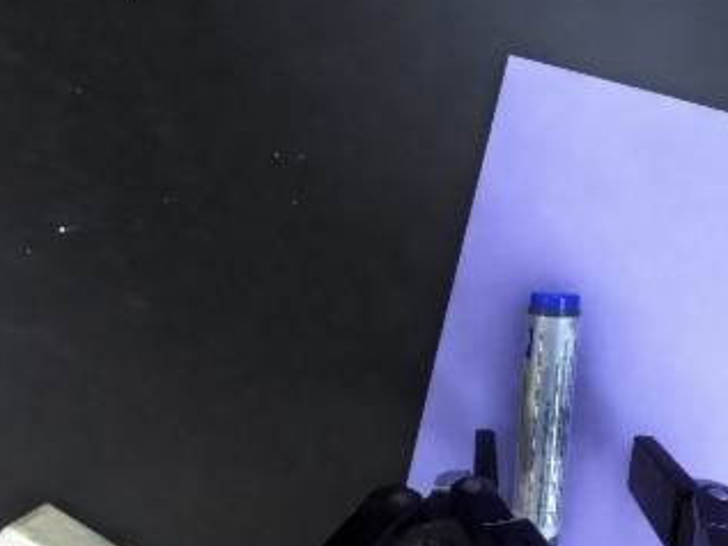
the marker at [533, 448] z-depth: 136 mm
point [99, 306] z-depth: 194 mm
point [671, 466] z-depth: 106 mm
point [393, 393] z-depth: 168 mm
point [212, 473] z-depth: 187 mm
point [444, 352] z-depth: 160 mm
